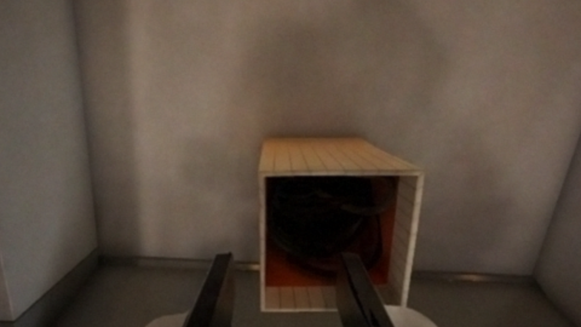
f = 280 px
far object the spot at (205, 17) vs the square container near (398, 224) = the spot at (205, 17)
camera depth of the spot at (219, 21) = 16.4 cm
closest between the spot at (326, 12) and the spot at (521, 184) = the spot at (326, 12)
est. distance the spot at (205, 17) to the square container near (398, 224) = 15.4 cm
depth at the spot at (91, 259) = 18.5 cm
the spot at (374, 0) depth = 16.7 cm
